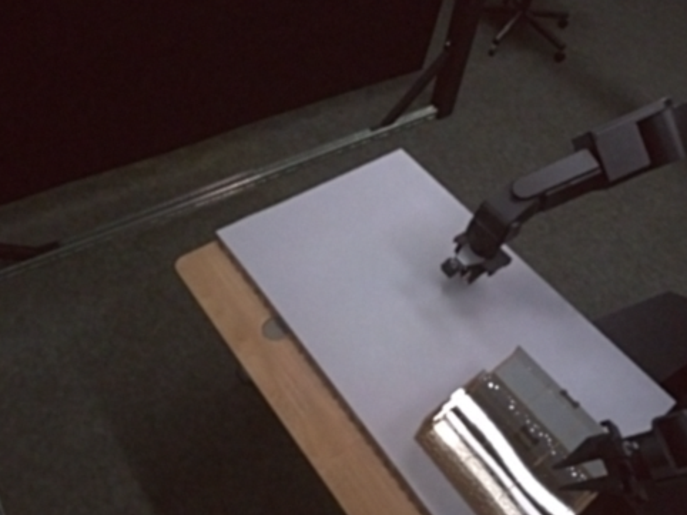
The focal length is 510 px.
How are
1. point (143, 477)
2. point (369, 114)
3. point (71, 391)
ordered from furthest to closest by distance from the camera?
point (369, 114), point (71, 391), point (143, 477)

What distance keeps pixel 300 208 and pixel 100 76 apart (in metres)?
0.84

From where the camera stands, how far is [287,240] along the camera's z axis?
41.70 inches

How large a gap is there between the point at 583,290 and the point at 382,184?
1020 millimetres

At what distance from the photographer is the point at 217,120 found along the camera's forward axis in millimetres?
1906

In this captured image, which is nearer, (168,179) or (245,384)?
(245,384)

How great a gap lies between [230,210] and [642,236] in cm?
160.8

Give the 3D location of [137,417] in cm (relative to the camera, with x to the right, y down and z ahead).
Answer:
(-56.7, 44.1, 140.8)

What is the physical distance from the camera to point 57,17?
4.446 ft

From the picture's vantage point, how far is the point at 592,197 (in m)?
2.07

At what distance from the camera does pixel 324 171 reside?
2044 mm

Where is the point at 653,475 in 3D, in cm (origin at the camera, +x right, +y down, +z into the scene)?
(38.8, 27.3, 60.0)

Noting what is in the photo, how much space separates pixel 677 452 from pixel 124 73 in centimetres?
163.6

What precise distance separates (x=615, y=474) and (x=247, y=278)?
0.71 metres

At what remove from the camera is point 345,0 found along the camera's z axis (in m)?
1.83

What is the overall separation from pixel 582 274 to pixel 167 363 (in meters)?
1.46

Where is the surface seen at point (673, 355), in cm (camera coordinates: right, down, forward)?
(92.5, 27.5, 135.6)

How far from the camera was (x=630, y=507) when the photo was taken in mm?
1107

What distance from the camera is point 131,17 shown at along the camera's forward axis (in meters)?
1.46

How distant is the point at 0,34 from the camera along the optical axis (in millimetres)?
1335

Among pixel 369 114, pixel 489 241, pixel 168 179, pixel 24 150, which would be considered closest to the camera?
pixel 489 241

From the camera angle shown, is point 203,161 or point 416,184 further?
point 203,161

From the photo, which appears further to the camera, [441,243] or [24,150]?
[24,150]
